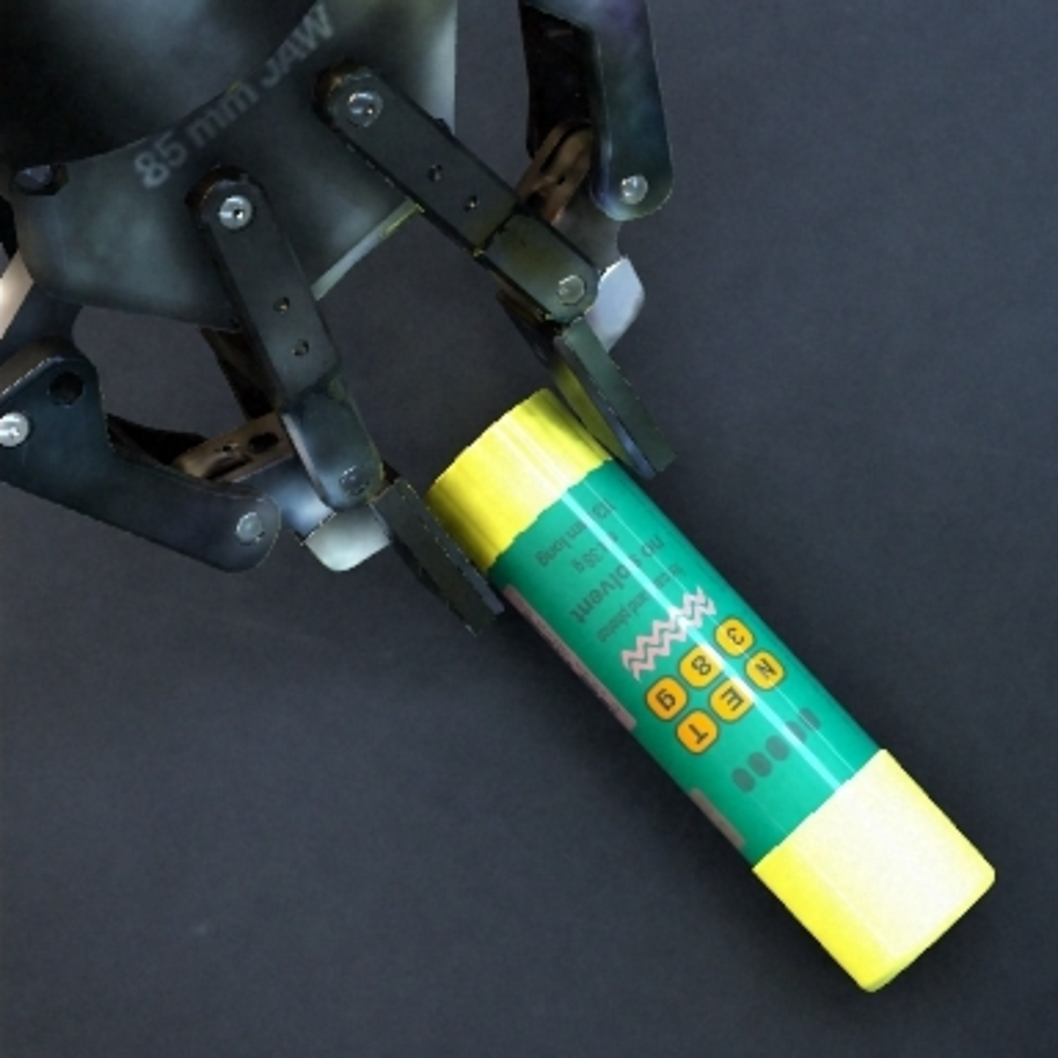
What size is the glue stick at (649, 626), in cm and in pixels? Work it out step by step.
Physical size ≈ 8.5 cm
Endpoints: (476, 439), (818, 809)
Size in pixels = √((818 − 476)² + (809 − 439)²) = 504 px
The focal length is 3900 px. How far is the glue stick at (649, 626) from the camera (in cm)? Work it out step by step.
Distance from the camera = focal length × physical size ÷ size in pixels = 3900 × 8.5 ÷ 504 = 65.8 cm
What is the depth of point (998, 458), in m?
0.69
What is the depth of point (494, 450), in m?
0.66
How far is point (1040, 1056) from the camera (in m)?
0.68
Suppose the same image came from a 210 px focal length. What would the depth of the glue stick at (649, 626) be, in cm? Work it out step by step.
Distance from the camera = focal length × physical size ÷ size in pixels = 210 × 8.5 ÷ 504 = 3.5 cm
